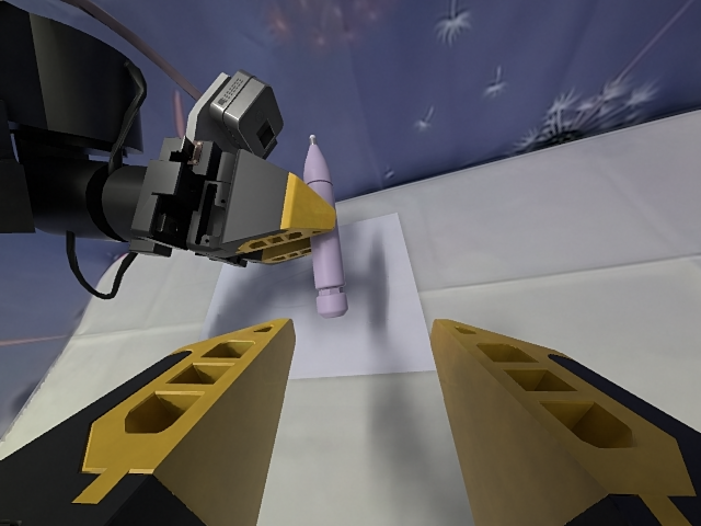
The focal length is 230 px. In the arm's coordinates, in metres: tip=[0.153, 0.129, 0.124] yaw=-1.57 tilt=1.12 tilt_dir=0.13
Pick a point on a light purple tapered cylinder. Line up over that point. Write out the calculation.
Light purple tapered cylinder: at (326, 279)
Spot straight below the gripper: (401, 377)
Gap right in the image ≈ -0.031 m
Gap up in the image ≈ 0.045 m
Image right, in the arm's axes = (cos(yaw), sin(yaw)) = (cos(-1.57), sin(-1.57)) = (0.001, -1.000)
Image up, in the arm's axes = (-sin(yaw), cos(yaw)) = (1.000, 0.001)
Move = gap right * image right + gap up * image up = -0.031 * (0.001, -1.000) + 0.045 * (1.000, 0.001) = (0.045, 0.031) m
Target = tip + move = (0.153, 0.129) + (0.045, 0.031) = (0.198, 0.160) m
Length of the move = sqrt(0.045^2 + 0.031^2) = 0.055 m
Lined up before moving (within 0.02 m)? 0.055 >= 0.02, so no
